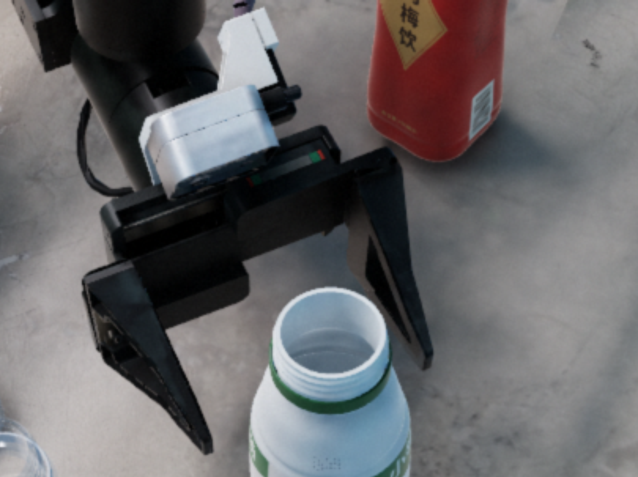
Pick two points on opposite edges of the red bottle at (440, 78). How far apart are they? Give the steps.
True span ≈ 6.8 cm
Edges: (368, 74), (502, 83)
Apparent span = sqrt((502 - 368)^2 + (83 - 74)^2) = 134 px
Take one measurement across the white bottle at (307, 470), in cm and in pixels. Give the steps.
True span ≈ 5.6 cm
Edges: (250, 470), (409, 470)
Apparent span = 409 - 250 = 159 px
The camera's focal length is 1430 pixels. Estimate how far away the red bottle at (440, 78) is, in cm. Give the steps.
Depth = focal length * true span / apparent span = 1430 * 6.8 / 134 = 72.6 cm
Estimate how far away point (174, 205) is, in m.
0.578
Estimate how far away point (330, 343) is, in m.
0.505
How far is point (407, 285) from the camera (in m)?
0.567
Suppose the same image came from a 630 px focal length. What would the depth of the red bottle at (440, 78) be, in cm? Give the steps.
Depth = focal length * true span / apparent span = 630 * 6.8 / 134 = 32.0 cm
